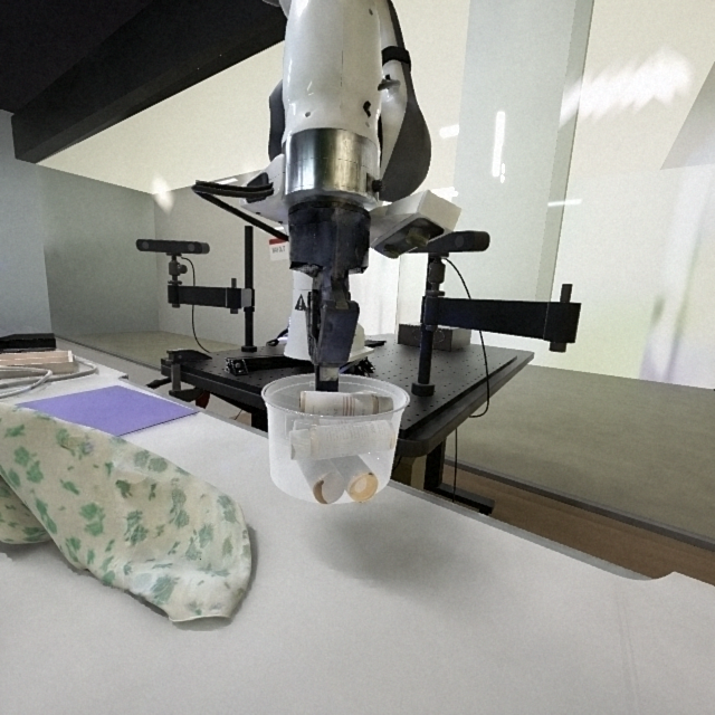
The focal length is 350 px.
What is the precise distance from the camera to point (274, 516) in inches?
12.64

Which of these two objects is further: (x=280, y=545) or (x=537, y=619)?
(x=280, y=545)

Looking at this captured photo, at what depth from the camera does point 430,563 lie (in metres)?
0.274

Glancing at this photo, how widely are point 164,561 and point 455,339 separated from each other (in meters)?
1.110

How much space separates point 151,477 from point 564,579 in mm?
327

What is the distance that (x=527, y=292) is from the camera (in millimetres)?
1668

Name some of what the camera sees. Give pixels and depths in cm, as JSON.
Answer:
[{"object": "clear round container", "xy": [341, 445], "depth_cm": 23.4}]

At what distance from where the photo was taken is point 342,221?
0.932 ft

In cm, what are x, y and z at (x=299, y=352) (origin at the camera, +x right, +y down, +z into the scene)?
(-11.7, -1.0, 70.5)

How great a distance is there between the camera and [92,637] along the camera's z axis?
0.667 feet

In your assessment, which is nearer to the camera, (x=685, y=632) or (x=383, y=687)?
(x=383, y=687)

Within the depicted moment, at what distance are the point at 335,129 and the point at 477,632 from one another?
367 mm

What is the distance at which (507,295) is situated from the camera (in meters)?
1.719

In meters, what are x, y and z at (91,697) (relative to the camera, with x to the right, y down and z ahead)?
(-0.134, 0.171, 0.174)

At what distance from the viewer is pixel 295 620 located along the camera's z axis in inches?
8.66

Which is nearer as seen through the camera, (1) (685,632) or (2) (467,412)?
(1) (685,632)

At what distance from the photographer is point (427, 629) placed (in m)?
0.219

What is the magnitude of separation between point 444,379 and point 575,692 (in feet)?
2.049
